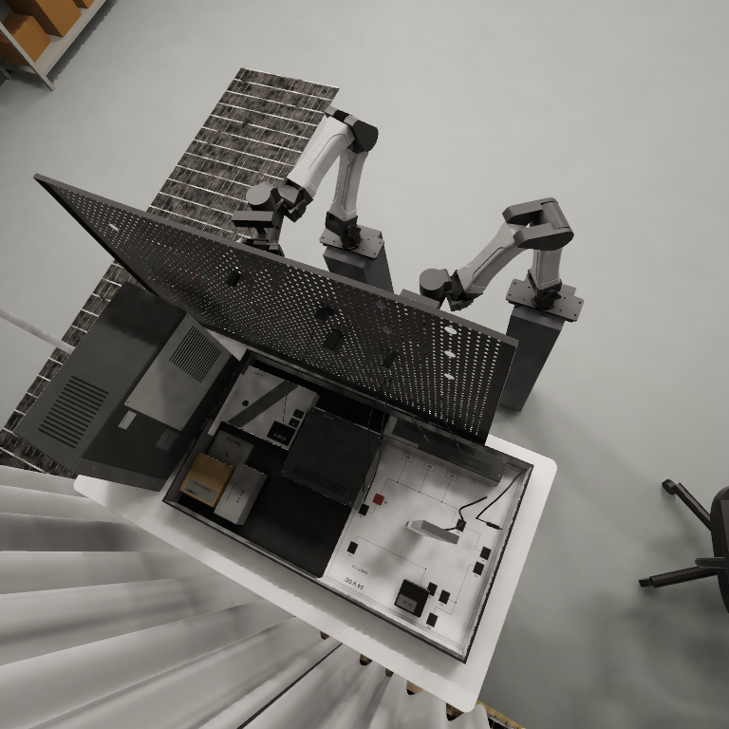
- Is it the computer tower located at 99,397 or the small carton located at 207,481 that's farther from the camera?
A) the computer tower
B) the small carton
- B
- Is it the sign stand located at 46,336 or the black box located at 414,604 that's farther from the camera?
A) the sign stand
B) the black box
- A
- Is it the grey adapter located at 252,484 or the point at 524,440 that's farther from the camera?
A) the point at 524,440
B) the grey adapter located at 252,484
- A
- Is it the point at 564,645 or the point at 67,363 that's farther from the camera?
A) the point at 67,363
B) the point at 564,645
- B
- Is it the point at 587,672 or the point at 542,346 that's farther from the camera?
A) the point at 587,672
B) the point at 542,346
- A
- Is it the point at 598,714 or the point at 678,331 that's farther from the camera?
A) the point at 598,714
B) the point at 678,331
- B
- how far the small carton located at 207,481 from the black box located at 414,604
A) 84 cm
B) 60 cm
- B
